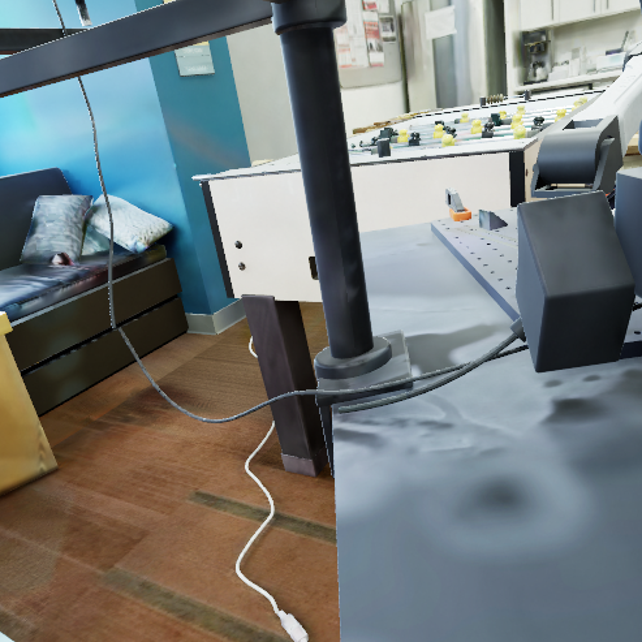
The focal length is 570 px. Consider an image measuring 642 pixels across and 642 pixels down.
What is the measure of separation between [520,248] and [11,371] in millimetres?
1774

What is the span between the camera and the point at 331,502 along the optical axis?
1506mm

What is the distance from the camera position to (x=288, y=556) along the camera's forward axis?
134.8 cm

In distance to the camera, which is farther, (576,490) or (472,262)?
(472,262)

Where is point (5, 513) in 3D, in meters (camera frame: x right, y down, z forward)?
(-0.942, 0.577, 1.704)

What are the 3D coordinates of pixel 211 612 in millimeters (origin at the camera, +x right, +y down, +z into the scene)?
(-237, 632, 1232)

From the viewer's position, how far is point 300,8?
0.331 meters

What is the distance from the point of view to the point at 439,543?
268 mm

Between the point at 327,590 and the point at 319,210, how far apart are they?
1.074 meters

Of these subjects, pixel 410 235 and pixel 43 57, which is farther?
pixel 410 235

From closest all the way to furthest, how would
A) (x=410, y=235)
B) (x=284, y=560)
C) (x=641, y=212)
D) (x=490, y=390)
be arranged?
(x=641, y=212) → (x=490, y=390) → (x=410, y=235) → (x=284, y=560)

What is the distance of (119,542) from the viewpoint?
58.95 inches

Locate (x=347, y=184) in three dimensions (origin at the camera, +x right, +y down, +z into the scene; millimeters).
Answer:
(18, -93, 389)

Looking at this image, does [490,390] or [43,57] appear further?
[43,57]

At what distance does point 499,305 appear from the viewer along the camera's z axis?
0.522 m

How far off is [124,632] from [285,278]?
0.847m

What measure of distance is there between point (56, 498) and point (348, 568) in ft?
5.703

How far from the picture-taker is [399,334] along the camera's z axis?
18.78 inches

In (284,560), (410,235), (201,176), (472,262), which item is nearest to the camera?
(472,262)

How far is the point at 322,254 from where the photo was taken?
402mm

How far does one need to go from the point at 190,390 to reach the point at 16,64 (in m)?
1.936

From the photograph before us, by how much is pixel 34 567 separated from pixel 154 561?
33.0 cm

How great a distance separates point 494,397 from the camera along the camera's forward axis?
37.9cm
